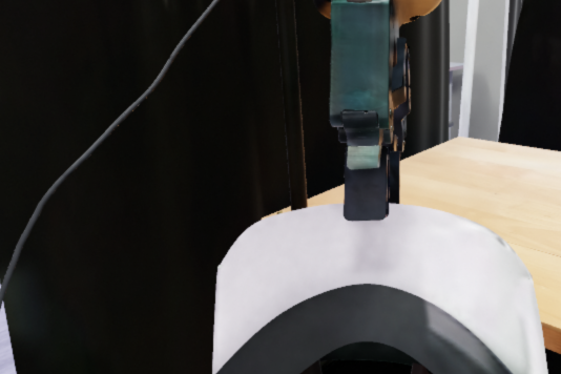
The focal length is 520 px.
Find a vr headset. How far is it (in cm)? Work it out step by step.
Pixel: (418, 266)
Endpoints: (213, 335), (542, 335)
Size in pixels = 542 - 213 = 329 px
Physical size ~ 16.9 cm
Distance from the camera = focal length * physical size / size in pixels = 520 * 16.9 / 329 = 26.7 cm
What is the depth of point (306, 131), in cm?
87.7
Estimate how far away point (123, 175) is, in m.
0.617
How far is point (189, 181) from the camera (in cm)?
71.1
